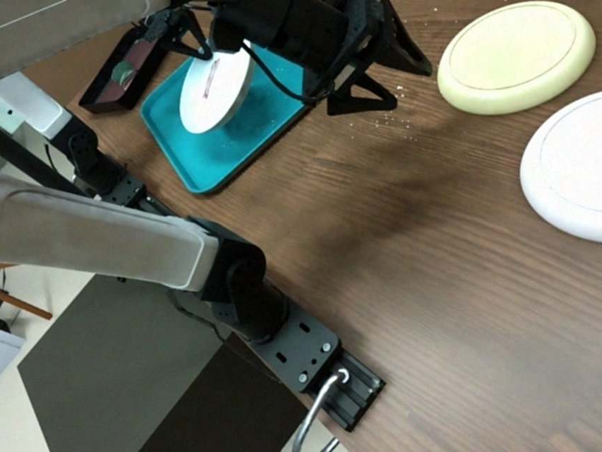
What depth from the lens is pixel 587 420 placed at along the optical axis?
0.38 metres

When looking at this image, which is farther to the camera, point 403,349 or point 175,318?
point 175,318

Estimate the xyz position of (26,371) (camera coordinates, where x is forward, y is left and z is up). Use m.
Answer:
(1.212, 0.719, -0.381)

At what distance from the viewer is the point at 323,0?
47.4cm

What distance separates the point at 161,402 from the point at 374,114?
705 mm

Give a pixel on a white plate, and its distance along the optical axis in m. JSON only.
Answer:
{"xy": [209, 87], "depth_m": 0.787}

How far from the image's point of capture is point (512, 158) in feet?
1.76

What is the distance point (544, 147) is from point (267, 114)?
1.467ft

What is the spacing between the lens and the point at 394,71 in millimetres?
706

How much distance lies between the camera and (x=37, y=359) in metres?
1.22

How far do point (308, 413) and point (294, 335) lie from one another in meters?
0.08

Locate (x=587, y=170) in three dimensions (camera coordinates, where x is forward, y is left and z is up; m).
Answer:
(0.466, -0.279, 0.054)

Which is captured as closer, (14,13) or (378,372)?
(14,13)

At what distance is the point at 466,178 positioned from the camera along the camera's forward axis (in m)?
0.55

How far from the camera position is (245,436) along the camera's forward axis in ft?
3.70

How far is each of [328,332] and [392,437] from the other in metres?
0.11

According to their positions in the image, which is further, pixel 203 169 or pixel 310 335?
pixel 203 169

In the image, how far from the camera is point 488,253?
492mm
